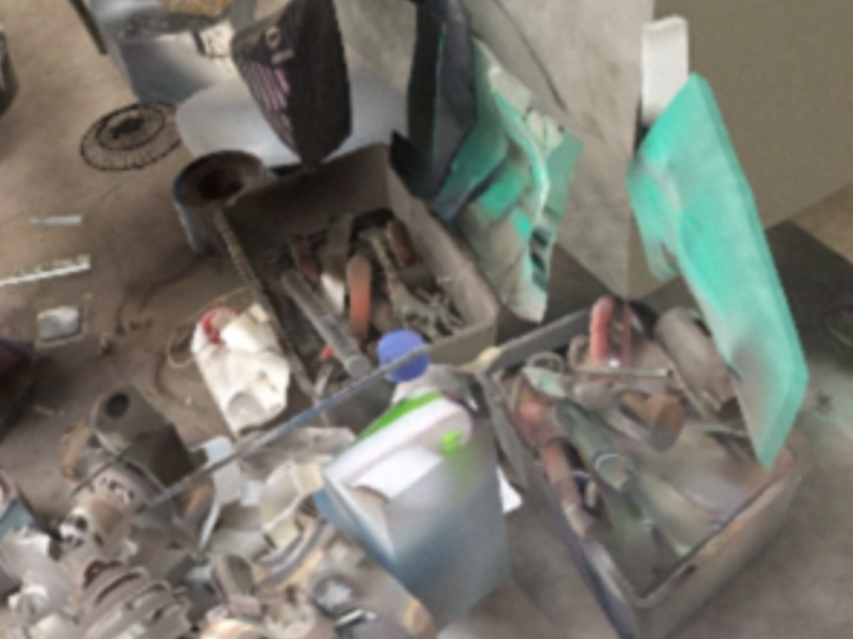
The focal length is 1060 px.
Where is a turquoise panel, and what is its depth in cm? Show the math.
Location: (678, 180)
Endpoints: (641, 47), (774, 462)
Span in pixels = sqrt((774 - 641)**2 + (462 - 47)**2) = 436 px
Real span ~ 37.0 cm
Distance from the camera = focal length * real span / span in pixels = 1060 * 37.0 / 436 = 90.0 cm
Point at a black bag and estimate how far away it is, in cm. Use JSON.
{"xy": [302, 70], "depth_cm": 121.2}
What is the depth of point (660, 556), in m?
0.872
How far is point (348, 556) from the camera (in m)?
0.848
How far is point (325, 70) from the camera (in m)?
1.191
